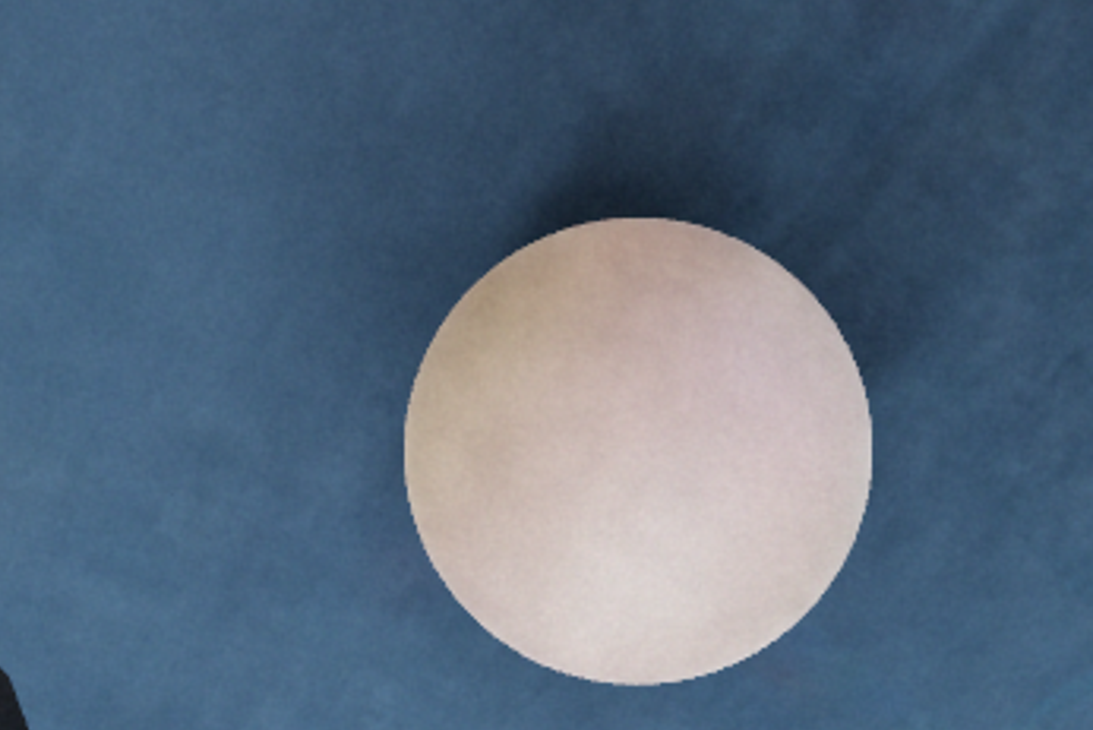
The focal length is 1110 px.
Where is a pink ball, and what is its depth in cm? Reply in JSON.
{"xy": [642, 519], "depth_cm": 12.3}
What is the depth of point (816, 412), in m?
0.130
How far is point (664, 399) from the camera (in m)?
0.123
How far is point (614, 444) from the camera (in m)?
0.123
